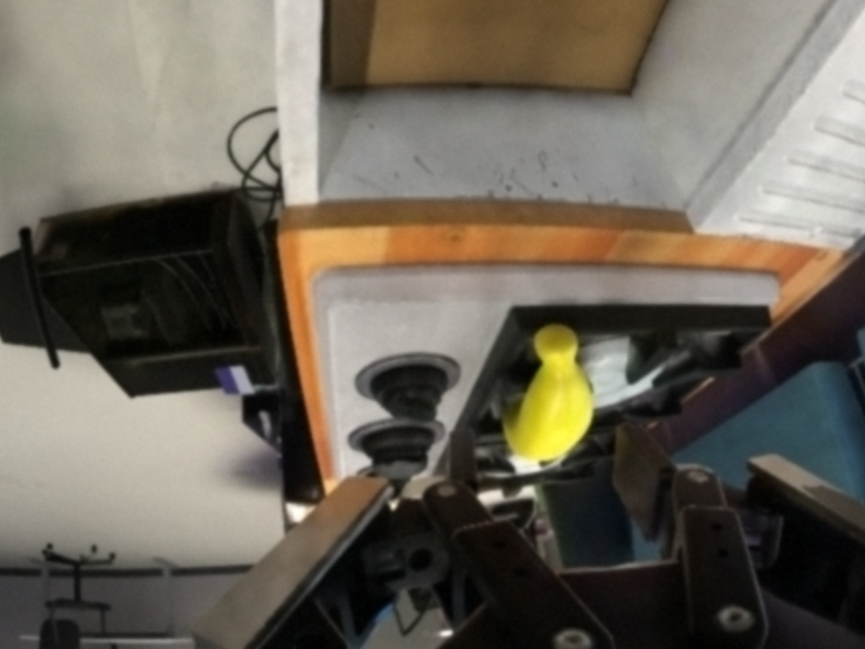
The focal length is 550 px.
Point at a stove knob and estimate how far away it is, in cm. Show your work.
Pixel: (388, 445)
Edges: (364, 452), (425, 452)
Size in the image = 425 - 364 = 61 px
Real size ~ 3.6 cm
Distance = focal length * real size / size in the image = 550 * 3.6 / 61 = 32.5 cm
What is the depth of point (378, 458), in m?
0.311
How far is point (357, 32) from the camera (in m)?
0.179
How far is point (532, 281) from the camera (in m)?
0.212
